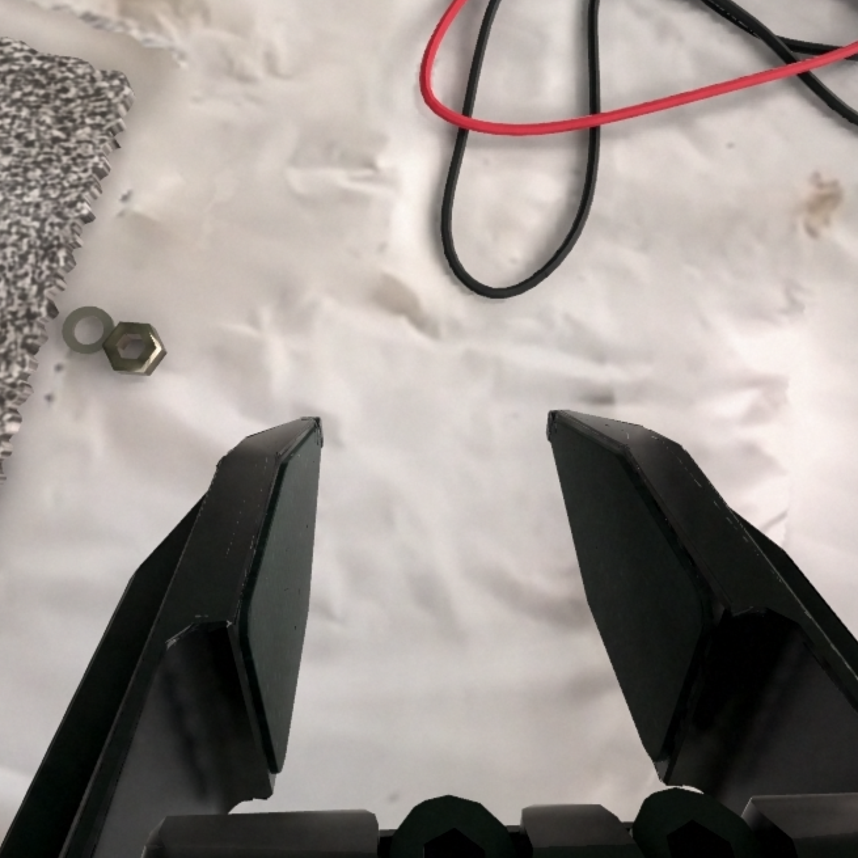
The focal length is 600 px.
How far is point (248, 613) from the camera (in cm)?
5.5
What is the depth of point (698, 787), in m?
0.066
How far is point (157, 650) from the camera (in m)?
0.050
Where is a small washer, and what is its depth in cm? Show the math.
Position in the image: (96, 347)
Opposite edges: (76, 351), (97, 308)
Span in pixels = √((97 - 76)² + (351 - 308)²) = 48 px
Real span ≈ 1.3 cm
Depth = focal length × real span / span in pixels = 600 × 1.3 / 48 = 16.2 cm
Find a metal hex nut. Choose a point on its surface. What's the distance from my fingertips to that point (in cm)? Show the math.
Where the fingertips would meet: pixel (435, 425), depth ≈ 10.5 cm
Metal hex nut: pixel (144, 368), depth ≈ 15.5 cm
Ahead = object depth - fingertip depth = 15.5 - 10.5 = 5.0 cm
Right of the fingertips ≈ -7.2 cm
Down from the fingertips ≈ -1.2 cm
Straight-line distance = √(ahead² + right² + down²) = √(5.0² + (-7.2)² + (-1.2)²) = 8.8 cm
